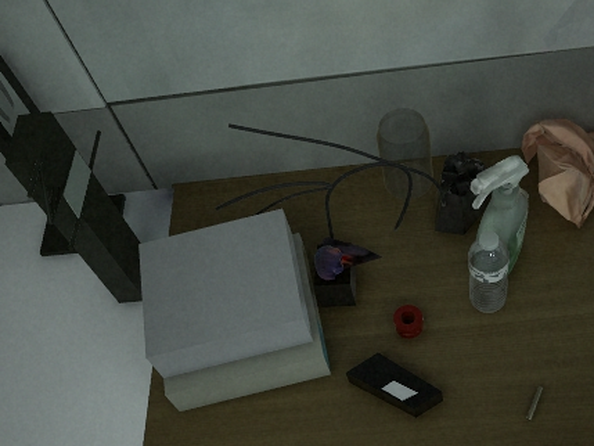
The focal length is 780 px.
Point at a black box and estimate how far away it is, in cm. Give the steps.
Pixel: (377, 370)
Edges: (358, 364), (431, 408)
Size in pixels = √((431 - 358)² + (408 - 364)²) = 85 px
Actual size ≈ 13.4 cm
Distance from the camera = focal length × actual size / size in pixels = 780 × 13.4 / 85 = 123.0 cm
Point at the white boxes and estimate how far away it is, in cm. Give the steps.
Pixel: (183, 283)
Edges: (142, 313), (300, 274)
Size in pixels = √((300 - 142)² + (313 - 274)²) = 163 px
Actual size ≈ 25.2 cm
Distance from the camera = focal length × actual size / size in pixels = 780 × 25.2 / 163 = 120.6 cm
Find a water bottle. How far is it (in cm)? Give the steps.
Pixel: (495, 288)
Edges: (469, 275), (506, 275)
Size in pixels = 506 - 469 = 37 px
Actual size ≈ 5.6 cm
Distance from the camera = focal length × actual size / size in pixels = 780 × 5.6 / 37 = 118.1 cm
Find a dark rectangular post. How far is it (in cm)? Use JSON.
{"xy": [79, 197], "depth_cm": 117.2}
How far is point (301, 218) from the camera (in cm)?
145.7
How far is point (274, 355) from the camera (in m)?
1.24
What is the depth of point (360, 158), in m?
1.49
